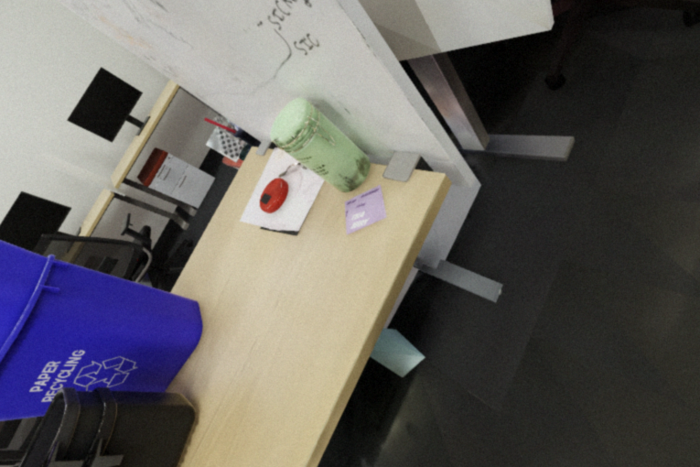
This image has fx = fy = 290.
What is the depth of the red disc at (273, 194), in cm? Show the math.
Actual span ≈ 9.0 cm
Endpoints: (265, 212), (282, 178)
Span in pixels = √((282 − 265)² + (212 − 178)²) = 38 px
Distance = focal length × actual span ÷ span in pixels = 290 × 9.0 ÷ 38 = 68.7 cm
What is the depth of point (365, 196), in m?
0.522
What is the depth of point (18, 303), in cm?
46.9
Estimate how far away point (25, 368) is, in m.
0.494
